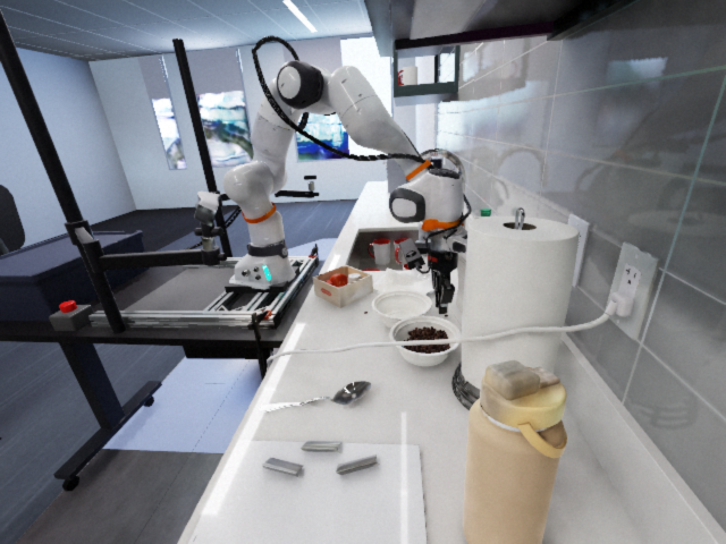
### Is it the case that the metal spoon seen at (346,392) is closer to the camera than the paper towel roll seen at (522,273)?
No.

### Is the wooden box seen at (336,299) more remote from the camera than the white cable seen at (624,305)?
Yes.

### Pixel (61,180) closer than 0.47 m to the lens?
No.

### What distance is the beige water bottle seen at (504,466) from the camera at (meters)? A rough figure will do.
It's 0.33 m away.

### Measured from the camera, is the empty white bowl seen at (399,307) farther than pixel (371,493)?
Yes.

### Checking: how far is pixel (429,486) from my camera right now (meters)? A rough figure will do.
The camera is 0.49 m from pixel (429,486).

